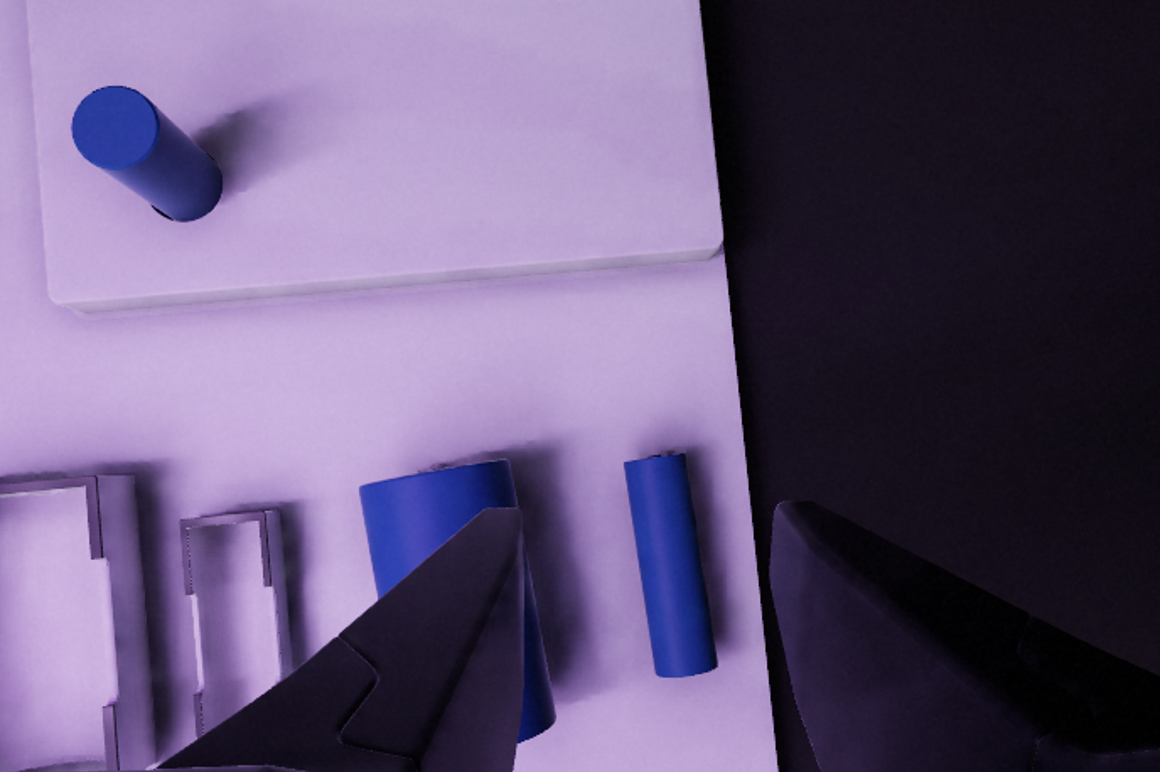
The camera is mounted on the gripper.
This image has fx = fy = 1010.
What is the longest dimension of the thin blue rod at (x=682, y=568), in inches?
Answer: 1.9
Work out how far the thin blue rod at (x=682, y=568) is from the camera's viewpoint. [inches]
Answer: 8.9
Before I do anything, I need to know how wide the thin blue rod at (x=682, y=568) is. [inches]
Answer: 0.6
